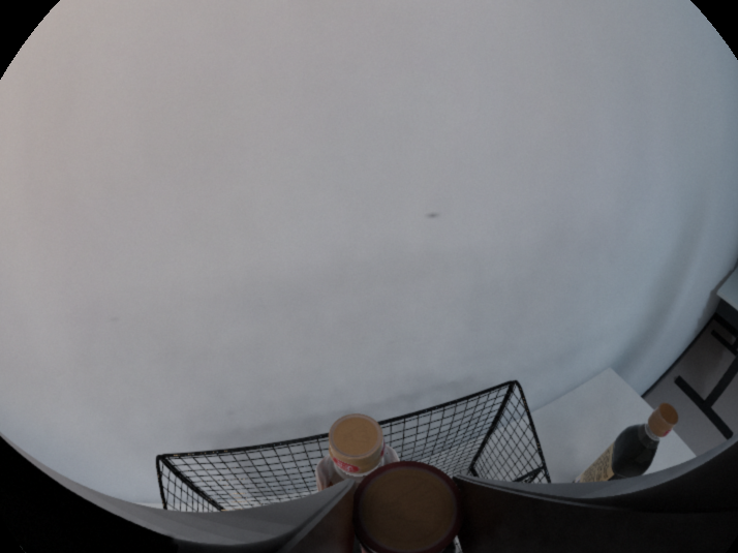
forward gap from the fingertips along the gripper's pointing direction to the black wire rack located at 499,412	8 inches
lateral move to align with the black wire rack located at 499,412	right by 5 inches
